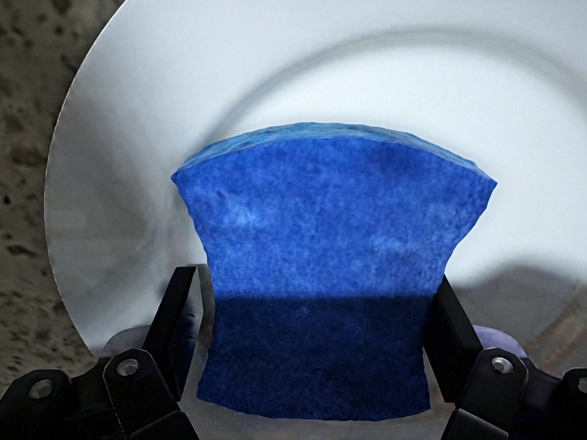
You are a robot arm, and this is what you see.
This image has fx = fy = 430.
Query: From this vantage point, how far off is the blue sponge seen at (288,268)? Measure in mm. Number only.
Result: 124
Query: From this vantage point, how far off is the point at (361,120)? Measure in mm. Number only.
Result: 126
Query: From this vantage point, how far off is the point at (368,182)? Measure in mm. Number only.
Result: 112
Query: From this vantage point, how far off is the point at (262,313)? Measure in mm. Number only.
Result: 133
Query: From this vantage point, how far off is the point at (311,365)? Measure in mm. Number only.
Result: 144
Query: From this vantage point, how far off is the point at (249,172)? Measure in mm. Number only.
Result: 108
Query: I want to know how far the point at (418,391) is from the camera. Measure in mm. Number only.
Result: 150
